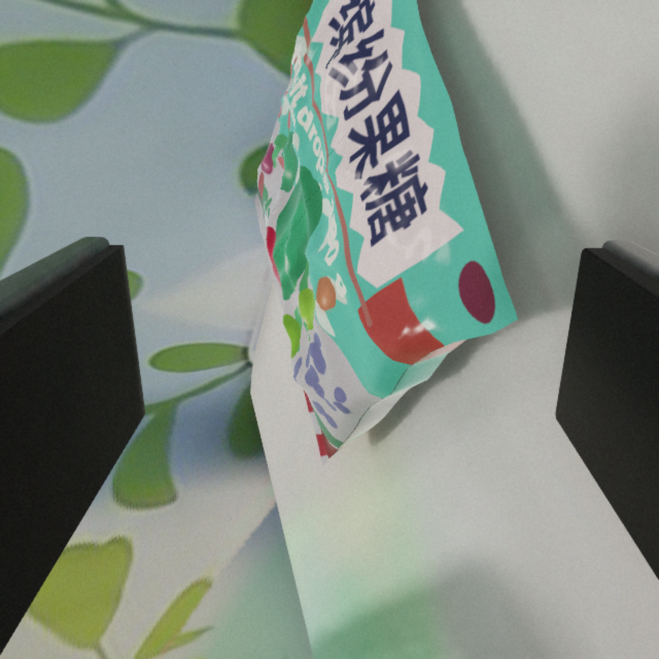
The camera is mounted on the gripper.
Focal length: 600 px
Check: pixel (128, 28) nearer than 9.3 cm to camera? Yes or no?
no
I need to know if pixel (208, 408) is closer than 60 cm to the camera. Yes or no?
yes
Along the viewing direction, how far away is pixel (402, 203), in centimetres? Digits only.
13.8
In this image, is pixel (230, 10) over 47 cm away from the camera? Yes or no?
no
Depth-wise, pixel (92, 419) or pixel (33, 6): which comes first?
pixel (92, 419)
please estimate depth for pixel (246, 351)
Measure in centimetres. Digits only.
40.0
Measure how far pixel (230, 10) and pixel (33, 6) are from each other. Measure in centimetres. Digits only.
5.8
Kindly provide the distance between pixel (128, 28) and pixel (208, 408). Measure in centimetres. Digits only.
28.9
